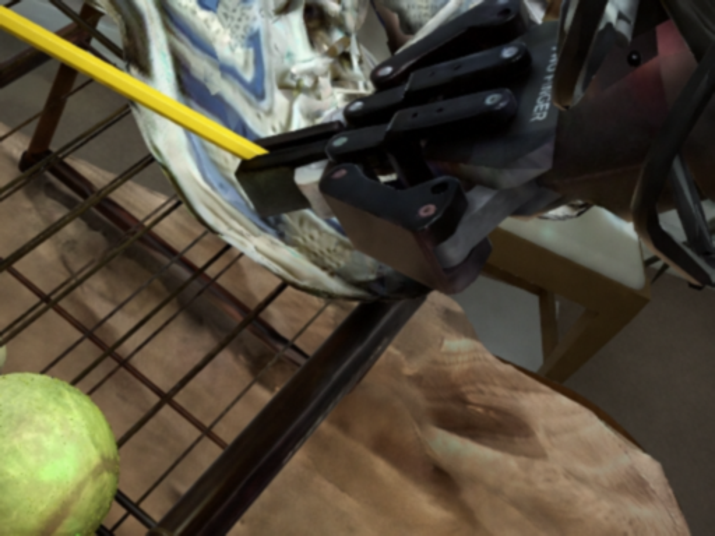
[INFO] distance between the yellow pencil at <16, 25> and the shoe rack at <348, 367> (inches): 16.0
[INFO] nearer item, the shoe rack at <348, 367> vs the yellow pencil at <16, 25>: yellow pencil
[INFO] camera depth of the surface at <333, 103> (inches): 23.1
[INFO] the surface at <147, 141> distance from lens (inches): 23.7
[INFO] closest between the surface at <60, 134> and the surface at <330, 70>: surface at <330, 70>
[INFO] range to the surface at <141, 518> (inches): 19.5
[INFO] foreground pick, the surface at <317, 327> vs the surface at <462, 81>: surface at <462, 81>
